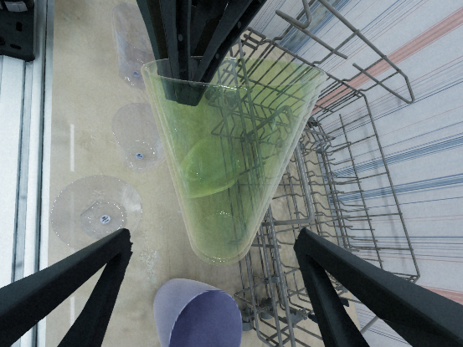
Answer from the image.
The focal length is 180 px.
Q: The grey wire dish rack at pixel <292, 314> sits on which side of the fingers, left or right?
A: Right.
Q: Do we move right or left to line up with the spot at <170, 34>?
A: Left.
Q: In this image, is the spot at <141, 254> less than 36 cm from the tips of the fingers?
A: Yes.
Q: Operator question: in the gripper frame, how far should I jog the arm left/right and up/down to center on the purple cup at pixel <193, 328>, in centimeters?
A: Left: 3.0 cm, then down: 22.8 cm.
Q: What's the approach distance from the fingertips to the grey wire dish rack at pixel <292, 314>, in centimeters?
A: About 8.4 cm.
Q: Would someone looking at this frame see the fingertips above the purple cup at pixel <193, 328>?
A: Yes.
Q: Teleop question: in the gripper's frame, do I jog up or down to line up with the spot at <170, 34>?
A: Up.
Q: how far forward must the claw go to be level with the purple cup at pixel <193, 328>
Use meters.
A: About 0.049 m.
